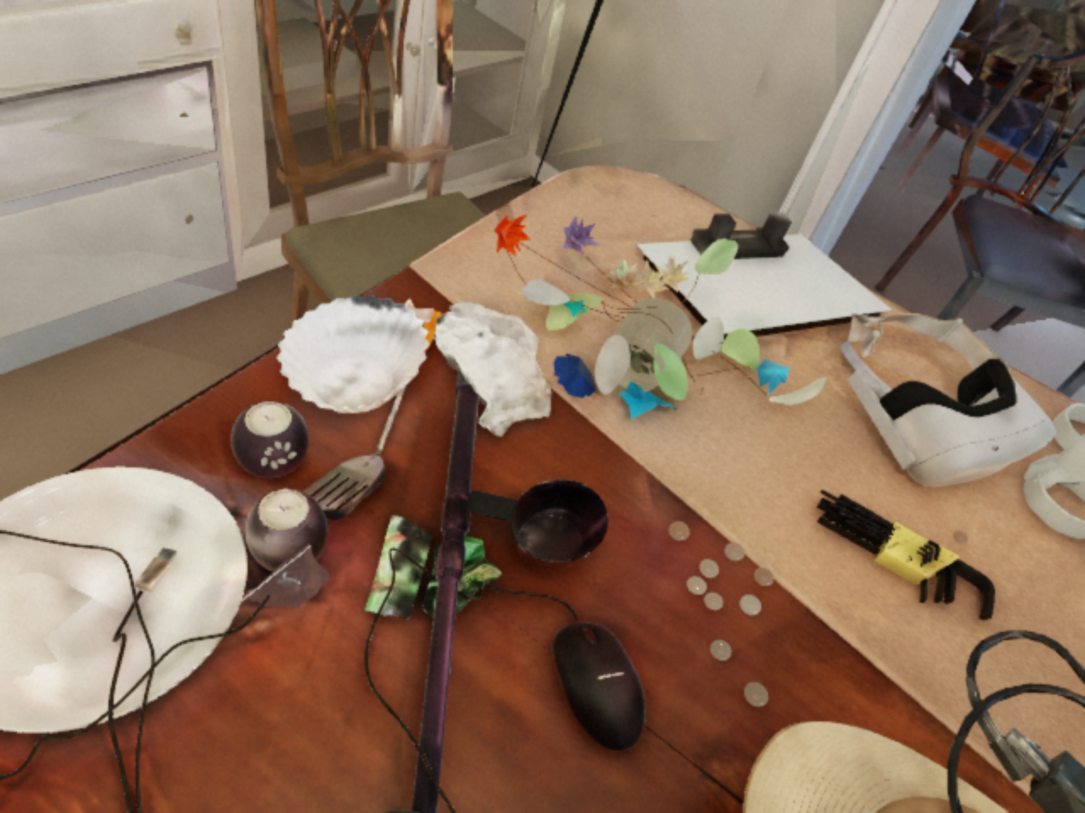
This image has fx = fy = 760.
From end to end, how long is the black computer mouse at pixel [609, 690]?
0.106 m
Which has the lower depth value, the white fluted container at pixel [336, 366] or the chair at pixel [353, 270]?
The white fluted container
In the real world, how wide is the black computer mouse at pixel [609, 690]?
0.062 m
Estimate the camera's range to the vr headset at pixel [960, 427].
0.822 m
